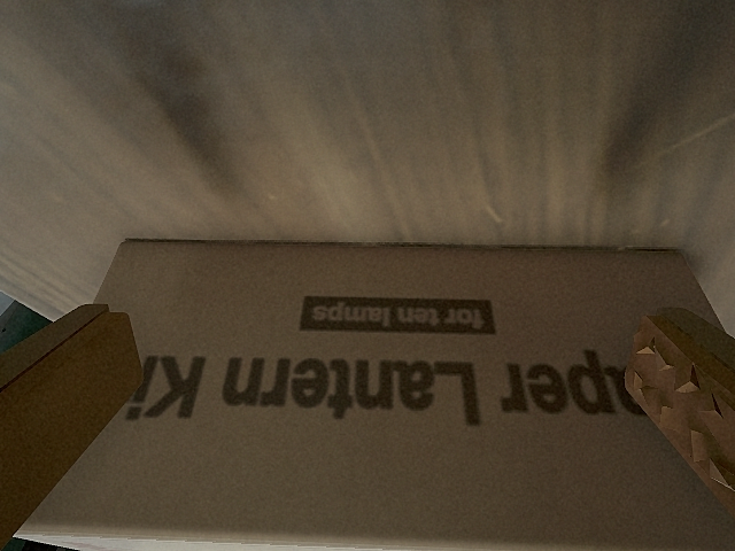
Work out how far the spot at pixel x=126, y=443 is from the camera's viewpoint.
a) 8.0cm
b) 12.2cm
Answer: a
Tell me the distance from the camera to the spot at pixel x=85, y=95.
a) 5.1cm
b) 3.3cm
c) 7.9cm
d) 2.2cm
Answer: c
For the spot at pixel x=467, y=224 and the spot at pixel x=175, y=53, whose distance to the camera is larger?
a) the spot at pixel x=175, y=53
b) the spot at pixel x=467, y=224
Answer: b
